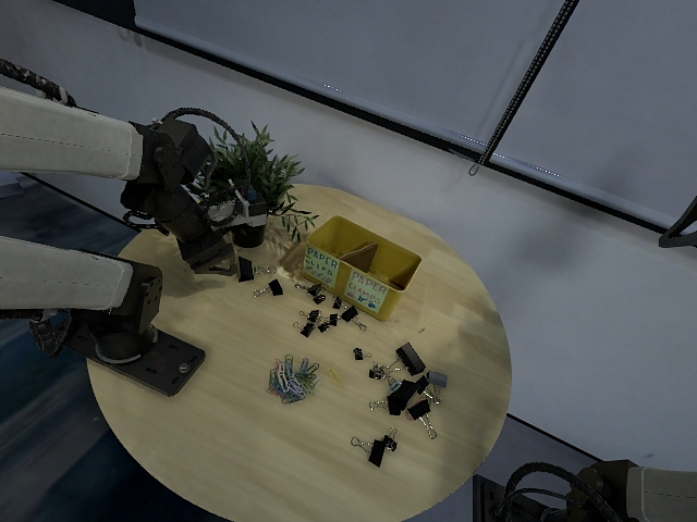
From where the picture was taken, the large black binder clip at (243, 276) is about 58.6 centimetres away.
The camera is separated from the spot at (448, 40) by 63.4 centimetres.
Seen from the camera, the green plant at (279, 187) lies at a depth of 56.0 centimetres.
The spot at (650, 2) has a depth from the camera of 50.6 centimetres.
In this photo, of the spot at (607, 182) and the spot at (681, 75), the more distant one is the spot at (607, 182).
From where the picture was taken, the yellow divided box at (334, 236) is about 67.7 centimetres away.
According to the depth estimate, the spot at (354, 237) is 65.5 centimetres from the camera.
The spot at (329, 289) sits 60.2 centimetres from the camera.
